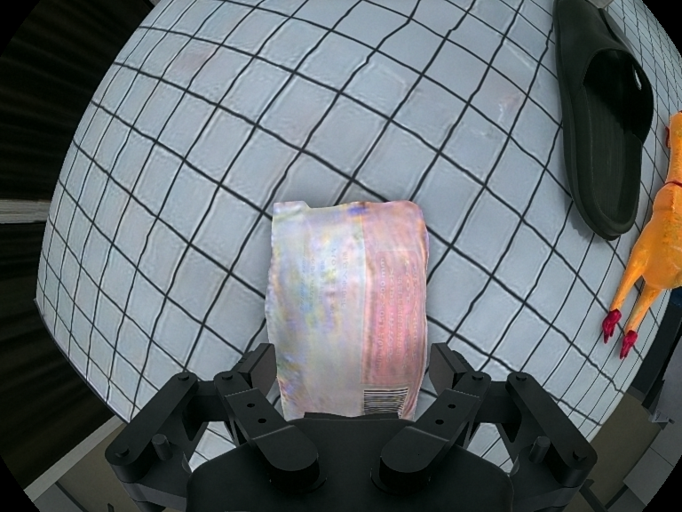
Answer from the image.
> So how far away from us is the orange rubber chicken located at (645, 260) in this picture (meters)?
0.135
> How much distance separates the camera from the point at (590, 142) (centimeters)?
12.3
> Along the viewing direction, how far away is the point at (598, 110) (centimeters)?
13.6
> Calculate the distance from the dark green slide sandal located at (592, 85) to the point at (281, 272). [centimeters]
30.8
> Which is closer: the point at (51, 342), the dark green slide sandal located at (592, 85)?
dark green slide sandal located at (592, 85)
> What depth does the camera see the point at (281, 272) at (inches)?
5.9
